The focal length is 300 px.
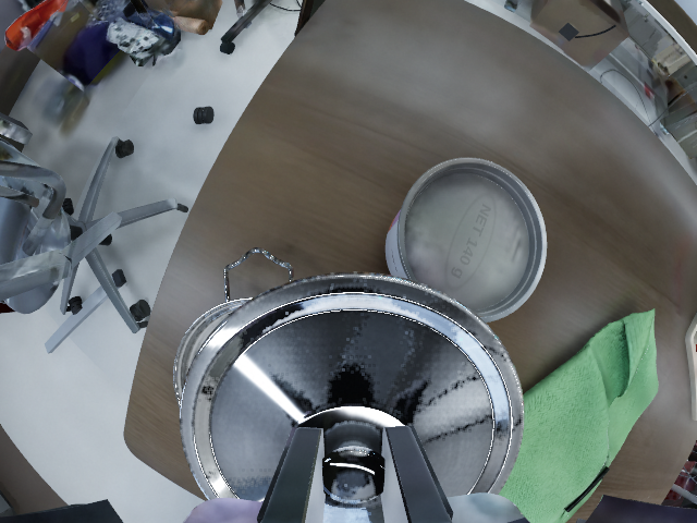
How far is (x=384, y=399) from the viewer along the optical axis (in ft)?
0.223

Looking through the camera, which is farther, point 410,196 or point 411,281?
point 410,196

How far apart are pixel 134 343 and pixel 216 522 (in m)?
1.133

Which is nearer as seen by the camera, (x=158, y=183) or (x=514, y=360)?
(x=514, y=360)

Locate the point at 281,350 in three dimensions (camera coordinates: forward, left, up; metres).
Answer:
(0.071, 0.016, -0.022)

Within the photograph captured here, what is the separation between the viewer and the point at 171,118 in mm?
891

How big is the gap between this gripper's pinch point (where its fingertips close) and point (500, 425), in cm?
4.2

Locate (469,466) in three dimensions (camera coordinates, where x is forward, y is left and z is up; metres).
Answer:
(0.069, -0.035, -0.059)

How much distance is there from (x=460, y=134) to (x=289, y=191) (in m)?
0.111

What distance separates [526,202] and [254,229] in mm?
141

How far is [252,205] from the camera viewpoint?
6.58 inches

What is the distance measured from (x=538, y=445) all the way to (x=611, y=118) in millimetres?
269

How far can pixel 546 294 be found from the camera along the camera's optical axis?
0.539 feet

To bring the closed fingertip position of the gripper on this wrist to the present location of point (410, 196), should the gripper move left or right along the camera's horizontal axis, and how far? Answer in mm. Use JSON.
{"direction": "right", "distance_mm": 22}

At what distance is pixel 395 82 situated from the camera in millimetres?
171

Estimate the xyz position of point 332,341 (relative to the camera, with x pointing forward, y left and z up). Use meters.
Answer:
(0.071, 0.004, -0.019)

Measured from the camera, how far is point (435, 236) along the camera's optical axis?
11.9cm

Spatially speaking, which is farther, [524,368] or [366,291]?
[524,368]

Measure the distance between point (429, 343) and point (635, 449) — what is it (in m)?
0.314

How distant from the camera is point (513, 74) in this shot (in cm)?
17.2

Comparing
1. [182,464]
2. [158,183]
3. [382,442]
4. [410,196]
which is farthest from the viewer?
[158,183]

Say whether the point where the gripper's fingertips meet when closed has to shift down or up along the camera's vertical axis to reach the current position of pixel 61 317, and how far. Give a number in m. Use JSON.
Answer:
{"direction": "down", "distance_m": 0.186}

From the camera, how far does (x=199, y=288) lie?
16.5 cm

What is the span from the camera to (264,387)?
0.070m

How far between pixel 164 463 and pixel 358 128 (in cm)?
26.7

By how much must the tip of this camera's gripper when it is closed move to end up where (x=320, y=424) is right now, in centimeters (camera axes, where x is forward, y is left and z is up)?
(0.2, 0.8, 1.0)

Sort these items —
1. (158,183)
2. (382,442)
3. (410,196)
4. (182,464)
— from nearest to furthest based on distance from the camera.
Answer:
(382,442), (410,196), (182,464), (158,183)
